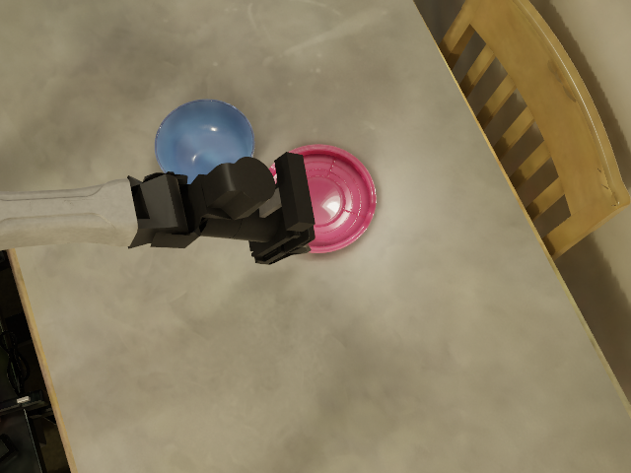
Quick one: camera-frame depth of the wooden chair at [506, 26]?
1.21 meters
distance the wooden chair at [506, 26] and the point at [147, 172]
0.59 meters
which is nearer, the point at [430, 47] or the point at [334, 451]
The point at [334, 451]
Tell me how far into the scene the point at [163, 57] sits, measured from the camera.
1.30 meters
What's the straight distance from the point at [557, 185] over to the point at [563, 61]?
0.18 meters
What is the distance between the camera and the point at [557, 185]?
1.20 meters
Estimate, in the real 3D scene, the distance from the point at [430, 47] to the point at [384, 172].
0.24 meters
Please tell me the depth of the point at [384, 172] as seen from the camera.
1.23 meters
